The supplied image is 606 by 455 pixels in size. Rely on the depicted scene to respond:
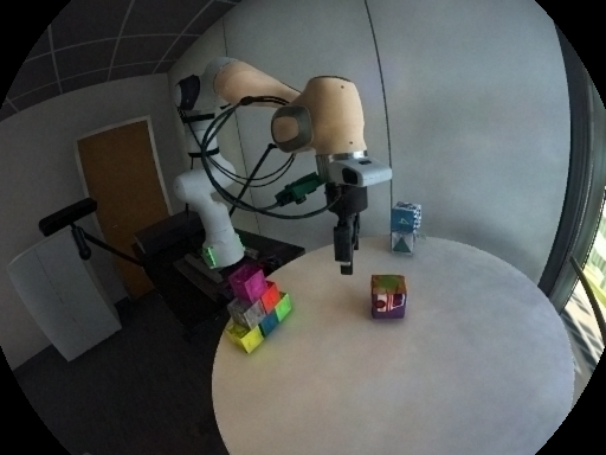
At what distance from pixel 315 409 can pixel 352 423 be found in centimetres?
7.0

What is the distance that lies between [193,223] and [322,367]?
124.6 cm

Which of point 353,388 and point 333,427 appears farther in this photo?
point 353,388

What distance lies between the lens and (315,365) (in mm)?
391

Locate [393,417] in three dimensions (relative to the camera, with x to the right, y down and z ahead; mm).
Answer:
(151, 317, 257)

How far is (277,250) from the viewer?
39.59 inches

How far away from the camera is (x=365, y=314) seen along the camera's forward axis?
0.499m

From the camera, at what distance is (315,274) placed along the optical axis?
0.684 metres

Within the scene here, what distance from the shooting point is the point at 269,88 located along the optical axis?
1.472ft

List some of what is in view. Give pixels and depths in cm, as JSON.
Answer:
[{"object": "patterned cube", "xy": [410, 223], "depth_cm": 64.7}, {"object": "gray block", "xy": [244, 311], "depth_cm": 42.3}, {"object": "magenta block", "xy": [252, 288], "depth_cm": 43.3}, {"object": "yellow block", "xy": [251, 340], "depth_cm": 43.8}, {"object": "green block", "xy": [282, 311], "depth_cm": 52.6}, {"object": "picture cube", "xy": [395, 298], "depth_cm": 43.3}]

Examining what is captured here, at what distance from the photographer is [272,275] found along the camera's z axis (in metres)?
0.709

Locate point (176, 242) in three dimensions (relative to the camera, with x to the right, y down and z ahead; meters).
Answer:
(-0.793, 0.093, 1.253)

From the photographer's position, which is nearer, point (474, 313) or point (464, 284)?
point (474, 313)

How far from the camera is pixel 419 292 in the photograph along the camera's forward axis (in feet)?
1.732

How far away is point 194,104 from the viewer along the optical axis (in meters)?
0.517

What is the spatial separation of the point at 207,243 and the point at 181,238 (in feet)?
1.946

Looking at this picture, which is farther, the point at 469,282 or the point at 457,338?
the point at 469,282

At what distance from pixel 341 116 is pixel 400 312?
41.6 centimetres
